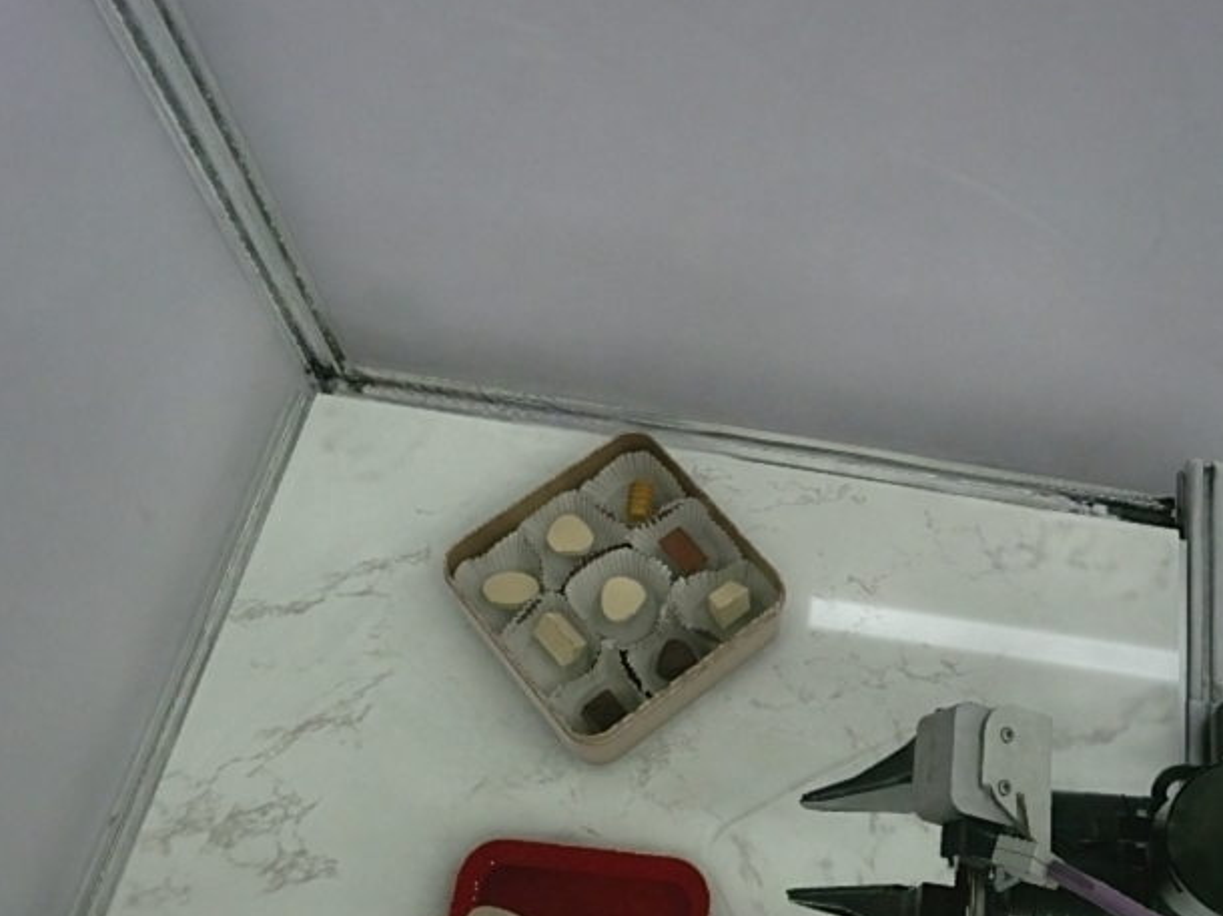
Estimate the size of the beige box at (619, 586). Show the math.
Real span ~ 19.7 cm
Edges: (509, 673), (720, 509)
Span in pixels = sqrt((720 - 509)**2 + (673 - 509)**2) = 267 px
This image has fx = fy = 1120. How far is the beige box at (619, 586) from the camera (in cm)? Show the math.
Distance = focal length * real span / span in pixels = 1120 * 19.7 / 267 = 82.6 cm
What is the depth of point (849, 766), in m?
0.791
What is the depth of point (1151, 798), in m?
0.476
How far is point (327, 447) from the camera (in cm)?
88.6
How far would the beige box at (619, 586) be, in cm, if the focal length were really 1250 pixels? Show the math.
Distance = focal length * real span / span in pixels = 1250 * 19.7 / 267 = 92.2 cm
